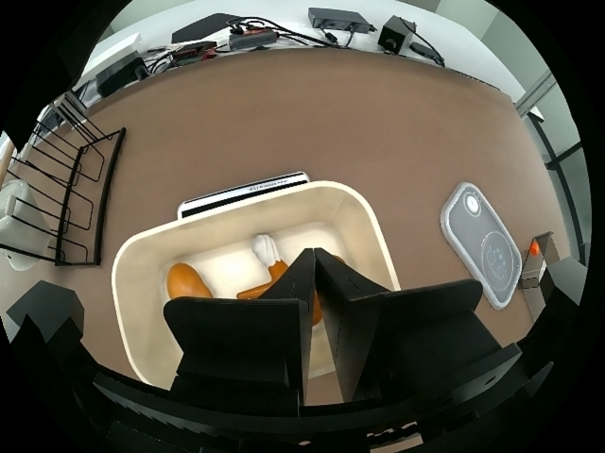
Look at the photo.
I need to know: is the big adapter located at (394,41) nearer the camera than the grey rounded rectangular tray located at (481,242) is?
no
What is the direct line distance between pixel (267,252) and the big adapter located at (394,41)?
approximately 20.1 in
I'd like the distance from the camera to the dark grey flat box located at (327,22).
approximately 14.4 in
I wonder if the black wire cup rack located at (84,214) is further away from the camera than pixel (354,281).
yes
Tell me how far it is between the grey rounded rectangular tray located at (481,242) and the black wire cup rack located at (84,214).
approximately 23.5 in
What's the 3D distance pixel (95,282) to the dark grey flat box located at (327,22)?
approximately 27.6 in
